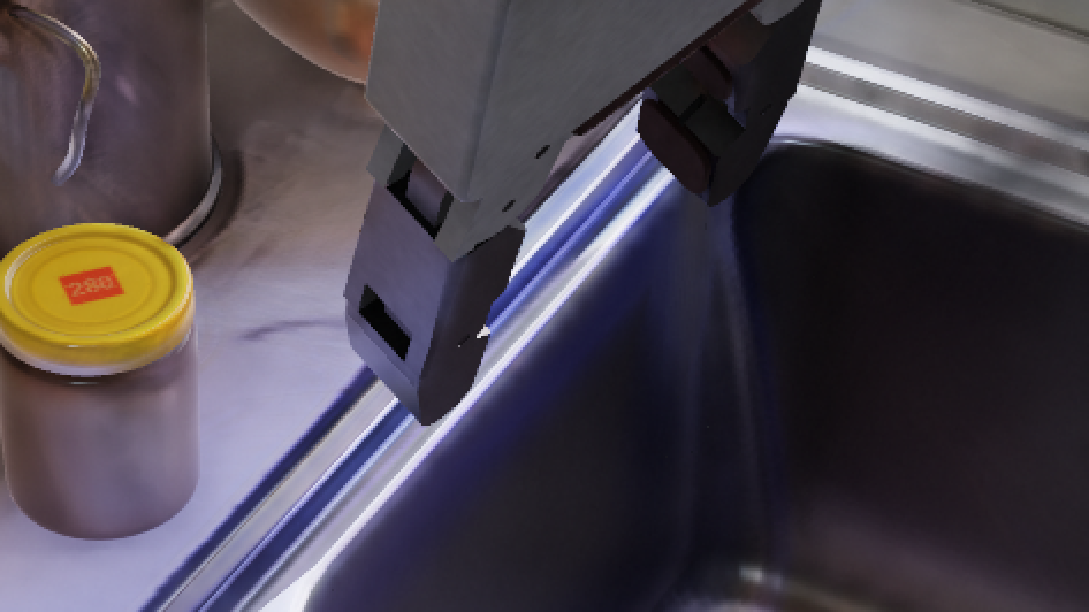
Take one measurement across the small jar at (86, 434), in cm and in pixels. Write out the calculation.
Real span ≈ 6.5 cm
Endpoints: (2, 440), (200, 427)
Apparent span = sqrt((200 - 2)^2 + (440 - 427)^2) = 198 px
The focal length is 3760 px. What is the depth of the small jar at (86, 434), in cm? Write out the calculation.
Depth = focal length * real span / apparent span = 3760 * 6.5 / 198 = 123.4 cm
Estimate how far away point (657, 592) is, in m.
1.527
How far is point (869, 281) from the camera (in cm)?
144.7
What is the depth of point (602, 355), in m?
1.402
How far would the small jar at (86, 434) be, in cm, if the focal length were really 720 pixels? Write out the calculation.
Depth = focal length * real span / apparent span = 720 * 6.5 / 198 = 23.6 cm
